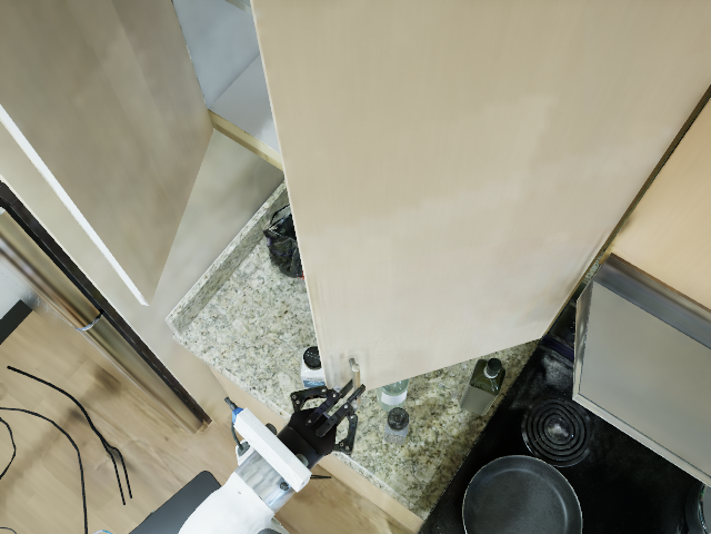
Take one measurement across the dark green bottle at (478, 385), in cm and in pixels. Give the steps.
Physical size ~ 7.6 cm
Opposite edges: (467, 380), (498, 394)
Size in the image = sqrt((498 - 467)**2 + (394 - 380)**2) = 34 px
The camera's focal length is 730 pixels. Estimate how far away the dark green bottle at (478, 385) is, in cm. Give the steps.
Distance = focal length * physical size / size in the image = 730 * 7.6 / 34 = 163.2 cm
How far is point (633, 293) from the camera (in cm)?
101.1
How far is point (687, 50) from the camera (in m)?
0.615
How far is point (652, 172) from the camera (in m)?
0.838
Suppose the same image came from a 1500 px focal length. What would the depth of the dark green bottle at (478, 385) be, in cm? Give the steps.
Distance = focal length * physical size / size in the image = 1500 * 7.6 / 34 = 335.3 cm
